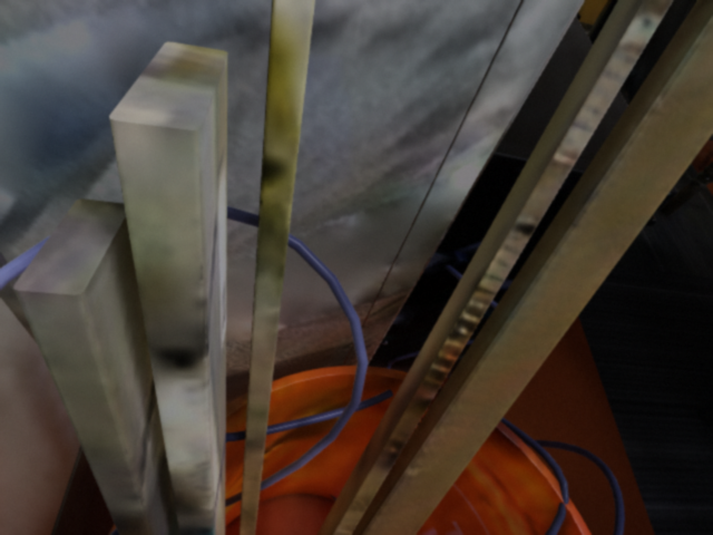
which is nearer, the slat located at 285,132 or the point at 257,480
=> slat located at 285,132
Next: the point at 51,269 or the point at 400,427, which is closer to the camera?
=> point at 51,269
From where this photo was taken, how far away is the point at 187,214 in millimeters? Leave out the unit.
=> 101
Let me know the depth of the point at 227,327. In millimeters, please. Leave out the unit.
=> 362
